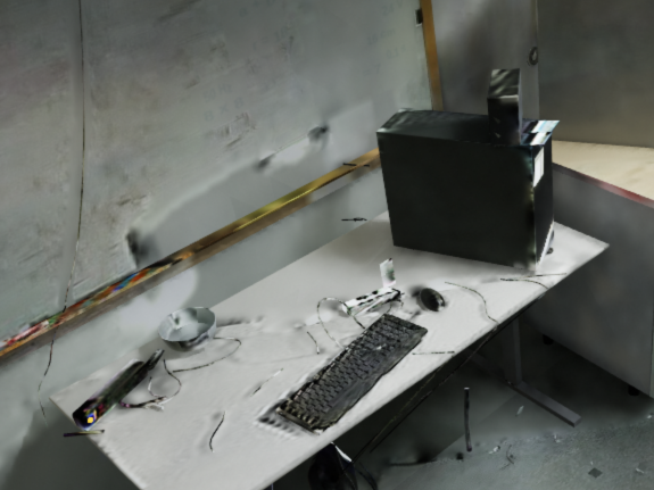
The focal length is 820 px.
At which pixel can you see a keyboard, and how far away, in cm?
[340, 396], 212.4 cm

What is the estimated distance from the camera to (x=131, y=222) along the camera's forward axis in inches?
92.69

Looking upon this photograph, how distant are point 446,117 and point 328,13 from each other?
487 millimetres

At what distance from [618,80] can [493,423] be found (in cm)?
125.7

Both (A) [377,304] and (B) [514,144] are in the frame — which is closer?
(B) [514,144]

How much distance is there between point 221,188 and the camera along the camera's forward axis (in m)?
2.496

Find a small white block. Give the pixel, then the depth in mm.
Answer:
(387, 272), 2352 mm

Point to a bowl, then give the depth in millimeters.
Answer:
(198, 326), 2491 millimeters

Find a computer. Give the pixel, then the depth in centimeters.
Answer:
(474, 196), 239.3 centimeters

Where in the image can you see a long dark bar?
[115,384]

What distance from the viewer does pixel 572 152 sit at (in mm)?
2624

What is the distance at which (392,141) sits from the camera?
8.009ft

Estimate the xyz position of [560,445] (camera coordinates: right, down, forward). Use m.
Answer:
(0.796, 0.684, 2.758)

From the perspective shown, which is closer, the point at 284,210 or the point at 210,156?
the point at 210,156

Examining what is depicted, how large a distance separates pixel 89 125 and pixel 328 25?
0.803m

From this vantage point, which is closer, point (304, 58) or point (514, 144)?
point (514, 144)

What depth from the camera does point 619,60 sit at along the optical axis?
2.456 metres

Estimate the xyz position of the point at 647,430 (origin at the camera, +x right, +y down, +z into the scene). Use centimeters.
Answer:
(109.4, 63.3, 274.1)

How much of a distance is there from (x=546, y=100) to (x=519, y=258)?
575 millimetres

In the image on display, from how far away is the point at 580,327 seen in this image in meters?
2.876

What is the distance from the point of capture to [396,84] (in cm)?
277.2

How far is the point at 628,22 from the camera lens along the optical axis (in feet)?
7.808
